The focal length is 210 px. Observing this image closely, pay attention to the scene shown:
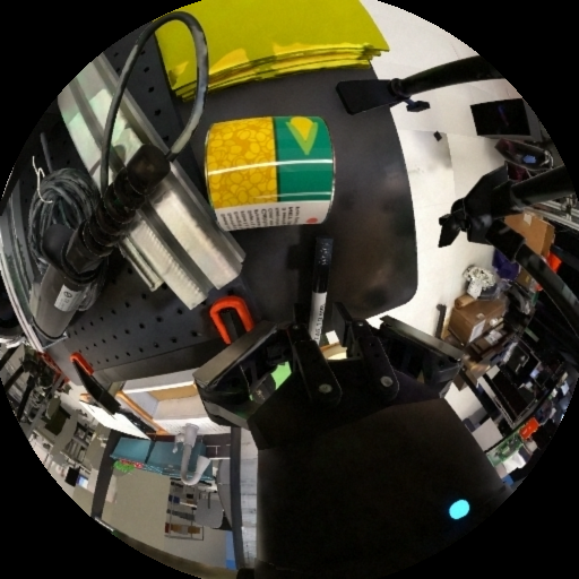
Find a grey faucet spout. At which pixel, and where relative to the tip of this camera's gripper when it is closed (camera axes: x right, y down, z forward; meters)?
(197, 475), offset (-0.271, 0.482, 0.189)

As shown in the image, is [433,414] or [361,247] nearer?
[433,414]

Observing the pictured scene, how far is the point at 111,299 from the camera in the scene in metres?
0.147

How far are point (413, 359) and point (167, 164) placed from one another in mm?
161

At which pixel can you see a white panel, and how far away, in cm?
(126, 422), 47.6 cm

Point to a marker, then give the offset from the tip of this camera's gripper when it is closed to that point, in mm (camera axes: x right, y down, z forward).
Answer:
(316, 322), offset (0, 10, 5)

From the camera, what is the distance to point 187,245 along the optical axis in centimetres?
9.8

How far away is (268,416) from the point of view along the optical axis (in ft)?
0.215

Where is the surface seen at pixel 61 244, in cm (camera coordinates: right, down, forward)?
(-13.9, -2.7, 7.0)

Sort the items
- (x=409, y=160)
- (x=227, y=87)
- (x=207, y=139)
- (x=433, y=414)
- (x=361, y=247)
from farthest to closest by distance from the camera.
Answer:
(x=409, y=160) → (x=361, y=247) → (x=227, y=87) → (x=207, y=139) → (x=433, y=414)

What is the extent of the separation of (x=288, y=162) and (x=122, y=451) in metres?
1.078

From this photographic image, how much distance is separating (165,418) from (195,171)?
0.766 meters

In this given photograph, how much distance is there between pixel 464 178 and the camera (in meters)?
0.774

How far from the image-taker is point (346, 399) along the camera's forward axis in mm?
72

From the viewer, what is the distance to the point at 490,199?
82 mm

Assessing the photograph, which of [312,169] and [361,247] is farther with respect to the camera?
[361,247]

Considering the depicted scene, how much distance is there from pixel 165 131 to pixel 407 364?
0.719ft

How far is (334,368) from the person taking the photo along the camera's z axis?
9.2cm

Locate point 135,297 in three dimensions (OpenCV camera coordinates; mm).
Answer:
(-137, 8, 149)

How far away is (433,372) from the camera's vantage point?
79 millimetres
